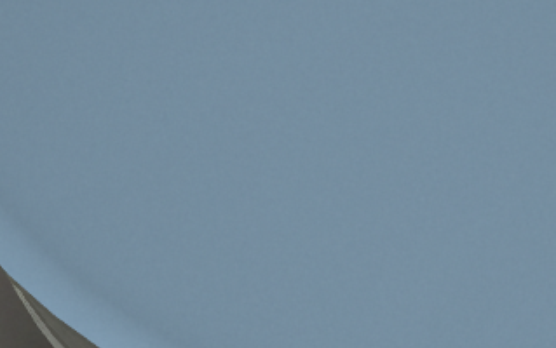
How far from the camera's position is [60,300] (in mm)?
592

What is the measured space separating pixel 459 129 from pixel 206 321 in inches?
1.40

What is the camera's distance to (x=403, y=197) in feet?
1.952

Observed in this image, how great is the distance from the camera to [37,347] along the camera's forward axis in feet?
2.949

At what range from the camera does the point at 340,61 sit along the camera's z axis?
59.8 cm

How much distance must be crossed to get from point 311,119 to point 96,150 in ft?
0.079

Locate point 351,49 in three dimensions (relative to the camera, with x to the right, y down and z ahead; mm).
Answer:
(8, -14, 598)

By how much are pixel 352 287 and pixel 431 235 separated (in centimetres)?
1.1

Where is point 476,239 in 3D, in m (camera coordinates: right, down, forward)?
(0.022, 0.007, 0.594)

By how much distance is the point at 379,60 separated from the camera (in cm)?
59.8

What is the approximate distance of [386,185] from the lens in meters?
0.595

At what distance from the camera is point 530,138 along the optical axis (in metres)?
0.596

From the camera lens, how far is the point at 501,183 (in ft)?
1.953

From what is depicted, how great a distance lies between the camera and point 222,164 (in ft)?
1.954

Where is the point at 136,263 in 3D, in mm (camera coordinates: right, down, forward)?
(-16, 10, 594)
